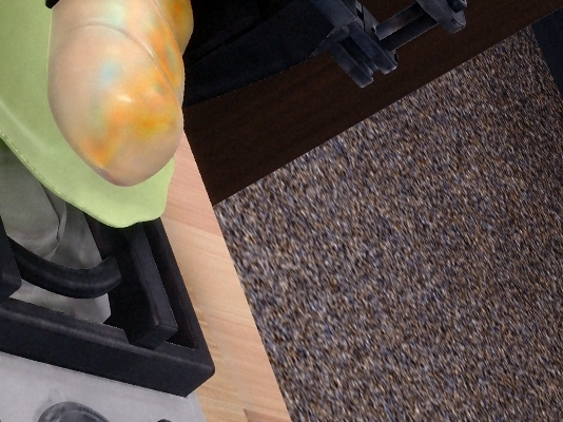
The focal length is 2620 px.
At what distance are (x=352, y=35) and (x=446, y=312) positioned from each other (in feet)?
6.517

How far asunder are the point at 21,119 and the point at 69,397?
0.064 m

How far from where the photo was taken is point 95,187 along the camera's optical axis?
1.960 feet

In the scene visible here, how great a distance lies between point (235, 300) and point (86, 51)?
0.212 m

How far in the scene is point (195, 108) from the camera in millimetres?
1301

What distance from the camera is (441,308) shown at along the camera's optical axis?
8.334 ft

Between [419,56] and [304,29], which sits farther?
[419,56]

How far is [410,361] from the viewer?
94.45 inches

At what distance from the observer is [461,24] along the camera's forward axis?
571mm

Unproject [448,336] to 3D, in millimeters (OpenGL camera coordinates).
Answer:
(161, -120, -2520)

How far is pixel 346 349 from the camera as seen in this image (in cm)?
227.8

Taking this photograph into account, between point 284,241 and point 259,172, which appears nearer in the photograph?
point 259,172

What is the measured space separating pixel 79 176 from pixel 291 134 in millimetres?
779

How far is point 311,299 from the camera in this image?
2265 millimetres

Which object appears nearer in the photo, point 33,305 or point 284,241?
point 33,305

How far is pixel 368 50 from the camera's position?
57.4cm

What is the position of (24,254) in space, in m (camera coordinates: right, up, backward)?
(-0.057, -0.010, -0.581)
